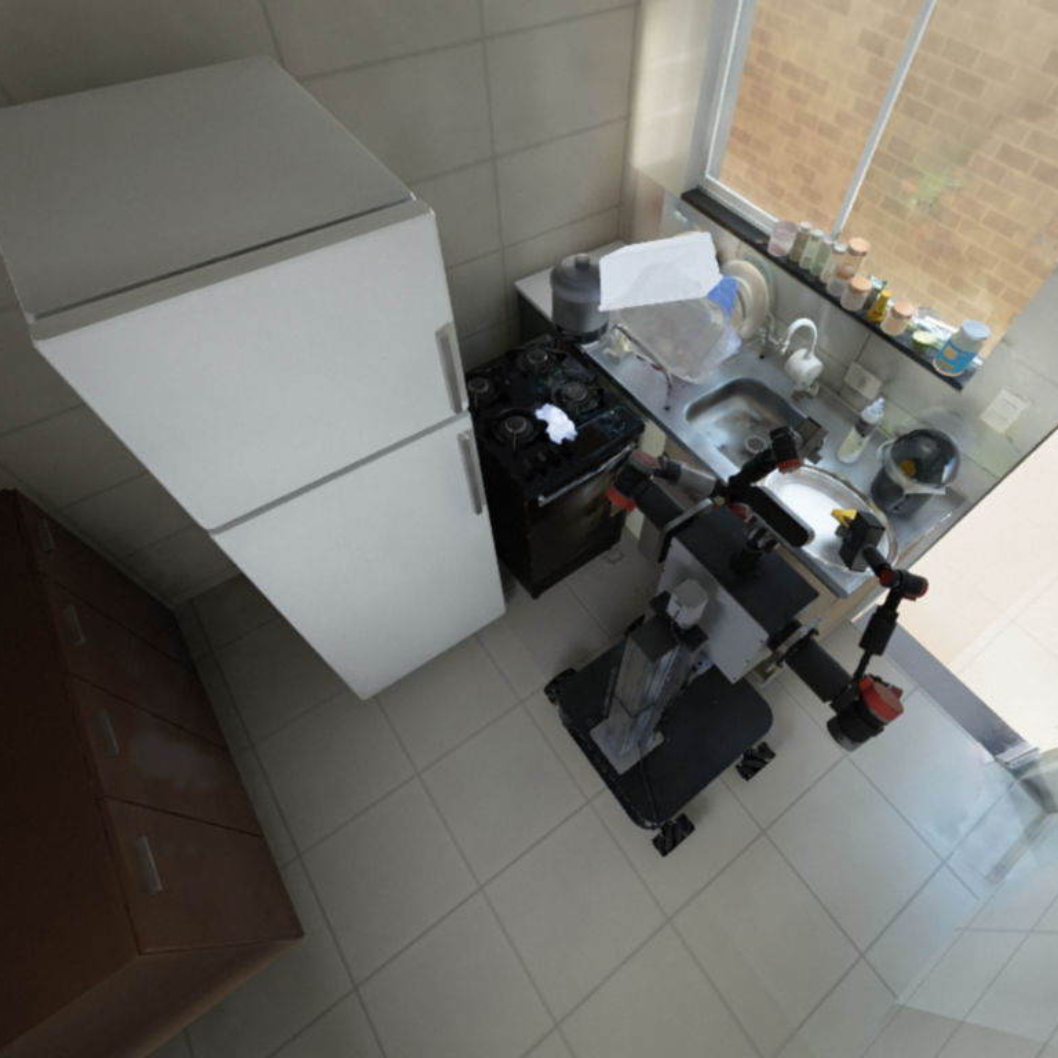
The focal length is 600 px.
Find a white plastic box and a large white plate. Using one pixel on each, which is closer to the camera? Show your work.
White plastic box: at (666, 274), depth ≈ 181.4 cm
Large white plate: at (759, 305), depth ≈ 203.0 cm
Depths: 181.4 < 203.0
Closer: white plastic box
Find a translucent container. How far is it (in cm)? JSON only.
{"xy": [697, 325], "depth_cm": 180.4}
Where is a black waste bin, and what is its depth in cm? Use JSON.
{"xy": [889, 485], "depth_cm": 178.9}
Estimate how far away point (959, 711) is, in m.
2.401
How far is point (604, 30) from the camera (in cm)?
191.5
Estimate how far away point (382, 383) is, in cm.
126.6
